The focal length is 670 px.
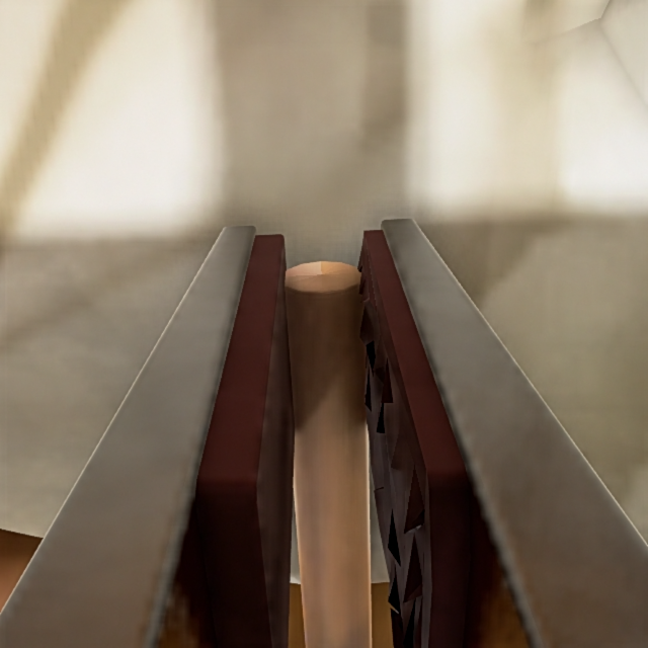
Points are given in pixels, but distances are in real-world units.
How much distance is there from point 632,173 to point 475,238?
2.3cm

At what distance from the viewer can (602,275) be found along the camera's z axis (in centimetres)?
9.9

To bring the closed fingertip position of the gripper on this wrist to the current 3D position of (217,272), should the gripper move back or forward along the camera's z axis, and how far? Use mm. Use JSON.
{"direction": "back", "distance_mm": 17}

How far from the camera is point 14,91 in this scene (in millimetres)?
89

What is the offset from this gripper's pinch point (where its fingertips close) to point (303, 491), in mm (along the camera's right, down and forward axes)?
(-2, 20, 2)

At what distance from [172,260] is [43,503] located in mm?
42

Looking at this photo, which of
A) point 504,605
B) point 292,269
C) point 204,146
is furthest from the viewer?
point 204,146

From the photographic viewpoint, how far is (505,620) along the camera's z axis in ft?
0.088

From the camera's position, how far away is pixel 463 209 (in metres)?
0.095

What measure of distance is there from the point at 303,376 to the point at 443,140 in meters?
0.043

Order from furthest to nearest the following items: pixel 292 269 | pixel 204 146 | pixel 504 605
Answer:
pixel 204 146
pixel 292 269
pixel 504 605

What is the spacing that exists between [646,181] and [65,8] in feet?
0.269

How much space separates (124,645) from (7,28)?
0.287 ft

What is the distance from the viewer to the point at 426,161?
0.093 metres

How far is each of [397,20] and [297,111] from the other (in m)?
0.017

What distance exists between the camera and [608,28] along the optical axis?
0.275 feet

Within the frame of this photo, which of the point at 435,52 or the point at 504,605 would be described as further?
the point at 435,52

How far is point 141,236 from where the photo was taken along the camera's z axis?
0.096 metres

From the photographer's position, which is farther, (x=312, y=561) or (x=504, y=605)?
(x=312, y=561)

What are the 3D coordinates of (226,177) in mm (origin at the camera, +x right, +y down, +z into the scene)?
(-14, -20, 93)

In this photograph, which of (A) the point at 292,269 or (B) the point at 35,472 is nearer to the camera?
(A) the point at 292,269

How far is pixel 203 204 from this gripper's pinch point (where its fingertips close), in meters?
0.030

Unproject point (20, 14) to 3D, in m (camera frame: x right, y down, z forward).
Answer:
(-0.039, -0.040, 0.086)

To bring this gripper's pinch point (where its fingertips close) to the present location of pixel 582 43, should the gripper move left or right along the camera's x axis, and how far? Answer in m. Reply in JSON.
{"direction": "right", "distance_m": 0.034}

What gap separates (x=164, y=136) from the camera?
0.091 meters

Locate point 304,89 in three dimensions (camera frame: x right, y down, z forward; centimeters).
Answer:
(-0.3, -3.2, 9.0)

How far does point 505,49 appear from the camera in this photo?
8.9 centimetres
